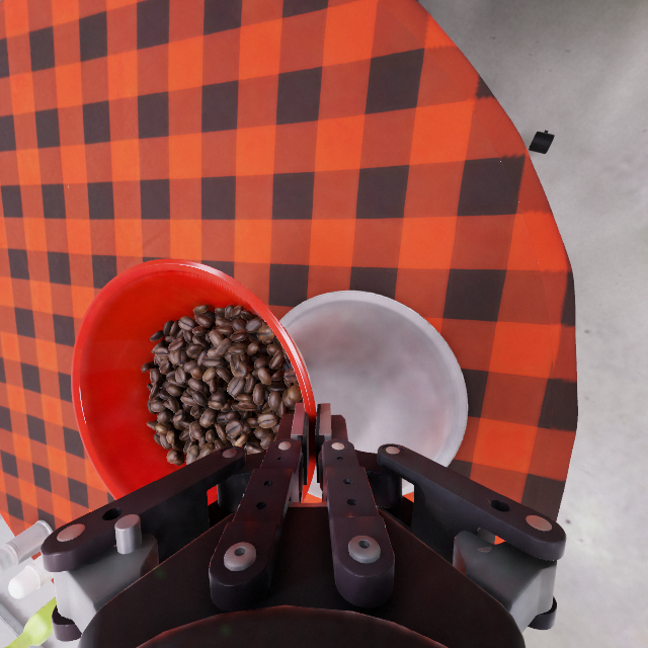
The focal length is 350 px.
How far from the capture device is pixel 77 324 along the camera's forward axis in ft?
1.46

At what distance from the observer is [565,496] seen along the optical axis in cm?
95.3

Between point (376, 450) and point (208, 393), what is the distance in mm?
119

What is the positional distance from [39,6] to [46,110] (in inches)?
4.06

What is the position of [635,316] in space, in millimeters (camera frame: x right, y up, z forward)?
(742, 18, 833)

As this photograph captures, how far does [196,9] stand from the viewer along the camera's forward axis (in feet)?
1.04

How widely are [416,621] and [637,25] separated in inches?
46.19

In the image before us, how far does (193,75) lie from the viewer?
0.33 metres

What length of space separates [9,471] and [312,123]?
0.70m

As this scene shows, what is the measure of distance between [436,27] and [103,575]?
1.145 feet

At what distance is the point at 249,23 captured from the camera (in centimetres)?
30.0

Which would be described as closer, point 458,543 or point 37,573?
point 458,543

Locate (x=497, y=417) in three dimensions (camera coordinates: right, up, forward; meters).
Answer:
(0.140, -0.075, 0.281)

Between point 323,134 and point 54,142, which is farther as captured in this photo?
point 54,142

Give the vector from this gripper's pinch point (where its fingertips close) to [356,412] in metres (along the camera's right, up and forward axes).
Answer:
(0.027, -0.013, 0.066)

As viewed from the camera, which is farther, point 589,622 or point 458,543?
point 589,622

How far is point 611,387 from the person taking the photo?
34.40 inches

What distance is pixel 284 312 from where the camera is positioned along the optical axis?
335 millimetres

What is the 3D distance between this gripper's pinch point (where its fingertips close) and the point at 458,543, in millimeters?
96

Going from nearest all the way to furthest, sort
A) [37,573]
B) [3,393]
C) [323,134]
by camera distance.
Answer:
[323,134], [37,573], [3,393]

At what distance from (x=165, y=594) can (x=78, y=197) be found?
0.47 metres

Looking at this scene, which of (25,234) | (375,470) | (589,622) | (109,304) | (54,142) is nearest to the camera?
(375,470)

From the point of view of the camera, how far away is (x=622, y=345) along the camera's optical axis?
33.52 inches

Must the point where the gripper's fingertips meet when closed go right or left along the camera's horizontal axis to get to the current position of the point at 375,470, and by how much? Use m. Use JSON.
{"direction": "right", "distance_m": 0.022}

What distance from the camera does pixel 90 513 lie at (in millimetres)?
93

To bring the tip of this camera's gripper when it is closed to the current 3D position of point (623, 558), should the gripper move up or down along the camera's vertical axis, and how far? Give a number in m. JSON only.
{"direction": "down", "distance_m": 0.574}

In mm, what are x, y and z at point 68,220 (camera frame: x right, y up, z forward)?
(-308, 125, 421)
